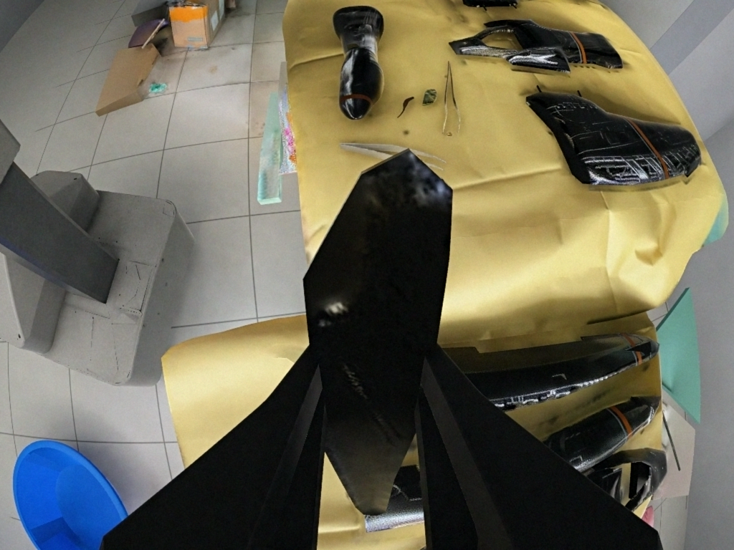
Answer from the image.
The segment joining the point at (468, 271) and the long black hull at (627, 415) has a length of 23.2 centimetres.
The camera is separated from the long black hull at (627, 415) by 24.4 centimetres.
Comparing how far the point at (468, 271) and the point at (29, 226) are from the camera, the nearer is the point at (468, 271).
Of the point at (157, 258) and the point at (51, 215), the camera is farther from the point at (157, 258).
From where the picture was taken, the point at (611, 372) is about 24.1 centimetres away.
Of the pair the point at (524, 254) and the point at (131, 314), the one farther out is the point at (131, 314).
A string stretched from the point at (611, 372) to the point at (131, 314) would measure 89.9 centimetres.
